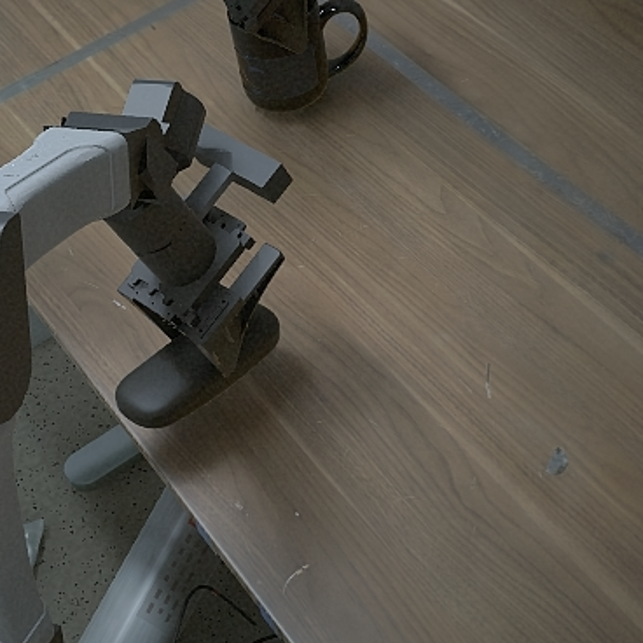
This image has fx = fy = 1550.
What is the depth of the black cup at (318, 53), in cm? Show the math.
True size ≈ 12.9 cm
Edge pixels: (237, 62), (363, 49)
Apparent size = √((363 - 237)² + (62 - 49)²) = 127 px
Distance = focal length × true size / apparent size = 1550 × 12.9 / 127 = 157.4 cm
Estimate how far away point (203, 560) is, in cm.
215.7
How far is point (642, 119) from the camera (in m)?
1.493
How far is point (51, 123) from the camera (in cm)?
167.1
